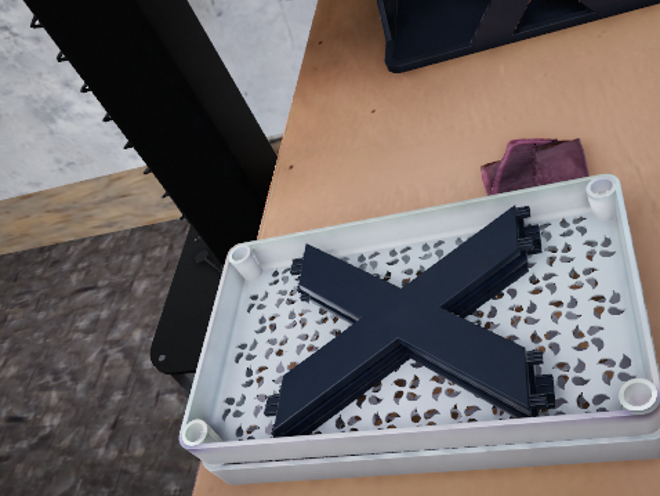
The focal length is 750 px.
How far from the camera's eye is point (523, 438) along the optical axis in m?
0.413

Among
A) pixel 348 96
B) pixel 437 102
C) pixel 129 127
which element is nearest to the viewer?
pixel 437 102

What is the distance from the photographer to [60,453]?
1.757 metres

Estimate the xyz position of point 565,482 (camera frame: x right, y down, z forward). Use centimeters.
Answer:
(13.4, 13.3, 42.4)

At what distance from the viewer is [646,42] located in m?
0.639

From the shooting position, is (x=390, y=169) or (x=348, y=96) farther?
(x=348, y=96)

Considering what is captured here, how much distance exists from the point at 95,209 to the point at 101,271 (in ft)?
0.619

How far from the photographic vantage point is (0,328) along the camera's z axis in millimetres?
2170

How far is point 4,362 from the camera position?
2.059m

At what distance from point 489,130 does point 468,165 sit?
4.2 cm

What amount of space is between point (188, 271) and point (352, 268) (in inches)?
37.16

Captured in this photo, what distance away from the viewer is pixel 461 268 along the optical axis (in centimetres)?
48.3

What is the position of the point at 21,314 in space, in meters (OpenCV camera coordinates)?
(-0.904, 0.194, 2.176)

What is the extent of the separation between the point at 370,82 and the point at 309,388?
39.1cm

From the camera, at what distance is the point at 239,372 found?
20.74 inches

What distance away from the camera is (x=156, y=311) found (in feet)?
6.425

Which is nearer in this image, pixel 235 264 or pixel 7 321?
pixel 235 264
